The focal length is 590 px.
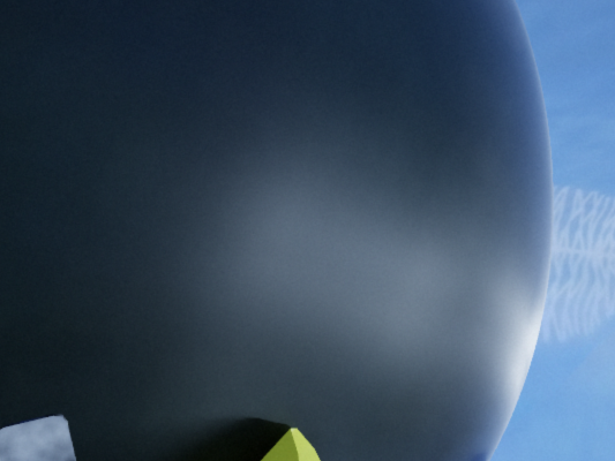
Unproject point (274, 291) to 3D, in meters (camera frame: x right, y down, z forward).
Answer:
(-0.003, 0.006, 0.059)

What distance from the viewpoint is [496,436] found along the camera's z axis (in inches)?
3.98

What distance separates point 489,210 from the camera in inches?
3.15

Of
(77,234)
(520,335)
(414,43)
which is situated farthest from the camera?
(520,335)

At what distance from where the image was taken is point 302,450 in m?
0.06

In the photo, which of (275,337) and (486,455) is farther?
(486,455)

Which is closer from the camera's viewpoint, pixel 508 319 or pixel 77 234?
pixel 77 234

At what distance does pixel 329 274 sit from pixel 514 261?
0.123 ft

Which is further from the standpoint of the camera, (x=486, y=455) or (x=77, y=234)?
(x=486, y=455)

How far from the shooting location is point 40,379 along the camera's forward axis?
5.1 cm

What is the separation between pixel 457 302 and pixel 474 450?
0.098ft

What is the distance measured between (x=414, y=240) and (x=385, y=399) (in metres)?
0.02

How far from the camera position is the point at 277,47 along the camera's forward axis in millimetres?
61

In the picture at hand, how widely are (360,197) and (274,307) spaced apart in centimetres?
1.5

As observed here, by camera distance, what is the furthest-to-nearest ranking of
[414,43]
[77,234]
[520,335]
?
1. [520,335]
2. [414,43]
3. [77,234]

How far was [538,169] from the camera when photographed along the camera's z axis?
0.318ft

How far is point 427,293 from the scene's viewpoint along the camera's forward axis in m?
0.07

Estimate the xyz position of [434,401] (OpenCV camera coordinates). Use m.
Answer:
(0.016, 0.022, 0.076)

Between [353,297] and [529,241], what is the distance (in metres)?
0.04

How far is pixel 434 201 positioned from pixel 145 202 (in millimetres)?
35

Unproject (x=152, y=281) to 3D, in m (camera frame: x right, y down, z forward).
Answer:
(-0.014, 0.005, 0.053)

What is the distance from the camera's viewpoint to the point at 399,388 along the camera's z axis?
70 millimetres

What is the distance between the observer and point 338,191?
63mm
